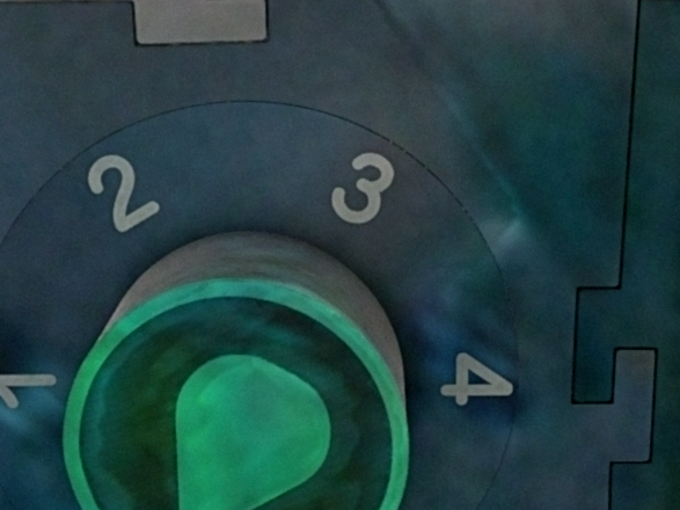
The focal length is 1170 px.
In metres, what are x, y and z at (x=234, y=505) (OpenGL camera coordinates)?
(-0.013, -0.030, -0.140)

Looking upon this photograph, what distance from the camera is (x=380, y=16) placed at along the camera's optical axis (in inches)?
5.74

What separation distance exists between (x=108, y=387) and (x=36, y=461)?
32mm

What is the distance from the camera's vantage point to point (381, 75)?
0.485 feet

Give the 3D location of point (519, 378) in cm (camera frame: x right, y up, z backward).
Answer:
(2.4, -1.7, -15.8)

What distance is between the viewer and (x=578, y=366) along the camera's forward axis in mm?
158

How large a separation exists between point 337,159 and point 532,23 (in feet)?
0.097

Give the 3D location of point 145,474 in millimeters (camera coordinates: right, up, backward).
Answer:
(-23, -26, -140)

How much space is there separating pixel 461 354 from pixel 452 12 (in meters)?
0.045

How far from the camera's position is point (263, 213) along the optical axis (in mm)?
153

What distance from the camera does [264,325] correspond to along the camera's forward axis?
135 millimetres

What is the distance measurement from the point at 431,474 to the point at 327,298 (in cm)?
3.8

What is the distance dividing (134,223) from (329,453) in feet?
0.132

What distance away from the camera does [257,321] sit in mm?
135

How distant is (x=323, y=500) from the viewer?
0.140m

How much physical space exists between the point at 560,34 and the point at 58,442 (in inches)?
3.40

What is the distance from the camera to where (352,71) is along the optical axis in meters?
0.148

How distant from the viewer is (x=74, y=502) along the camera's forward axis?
16.4 cm
